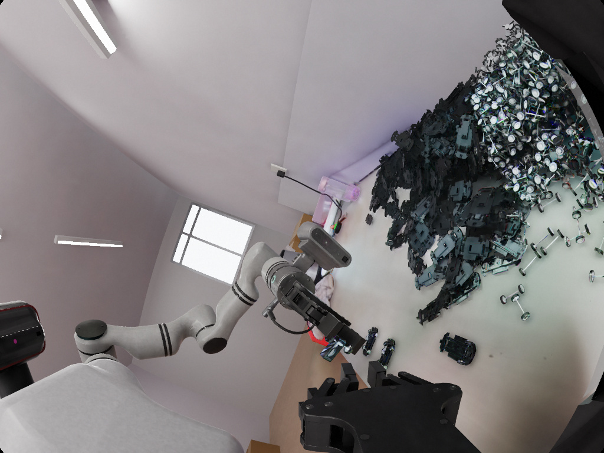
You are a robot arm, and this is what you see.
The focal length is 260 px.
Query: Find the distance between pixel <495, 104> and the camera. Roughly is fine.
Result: Around 9 in.
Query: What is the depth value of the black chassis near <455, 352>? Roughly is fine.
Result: Around 10 in.
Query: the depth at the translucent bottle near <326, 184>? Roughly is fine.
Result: Around 44 in.
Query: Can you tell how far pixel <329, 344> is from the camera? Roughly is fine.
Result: Around 8 in.
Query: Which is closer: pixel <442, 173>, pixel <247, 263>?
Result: Pixel <442, 173>.
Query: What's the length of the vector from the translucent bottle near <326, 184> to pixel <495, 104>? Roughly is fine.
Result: Around 36 in.
